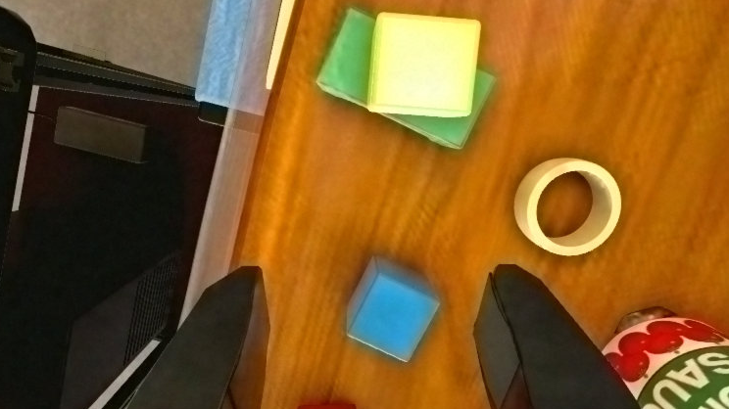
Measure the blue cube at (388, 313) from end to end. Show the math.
Physical size ≈ 3.9 cm
Endpoints: (372, 346), (411, 269)
Size in pixels = √((411 - 372)² + (346 - 269)²) = 86 px
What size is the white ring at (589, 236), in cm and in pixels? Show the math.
Physical size ≈ 4.1 cm
Endpoints: (551, 252), (582, 159)
Size in pixels = √((582 - 551)² + (252 - 159)²) = 98 px
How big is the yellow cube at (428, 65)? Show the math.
Physical size ≈ 3.2 cm
Endpoints: (370, 61), (475, 70)
Size in pixels = √((475 - 370)² + (70 - 61)²) = 105 px
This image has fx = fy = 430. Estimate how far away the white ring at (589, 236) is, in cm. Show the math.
Depth = focal length × physical size / size in pixels = 430 × 4.1 / 98 = 18.0 cm
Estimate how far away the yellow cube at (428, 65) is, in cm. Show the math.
Depth = focal length × physical size / size in pixels = 430 × 3.2 / 105 = 13.1 cm
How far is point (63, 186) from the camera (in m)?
0.72
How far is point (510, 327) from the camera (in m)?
0.08
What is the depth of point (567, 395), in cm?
7.1
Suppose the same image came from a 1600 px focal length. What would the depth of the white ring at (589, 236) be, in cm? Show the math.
Depth = focal length × physical size / size in pixels = 1600 × 4.1 / 98 = 66.9 cm
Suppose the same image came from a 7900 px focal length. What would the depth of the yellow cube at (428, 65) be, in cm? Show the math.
Depth = focal length × physical size / size in pixels = 7900 × 3.2 / 105 = 240.8 cm
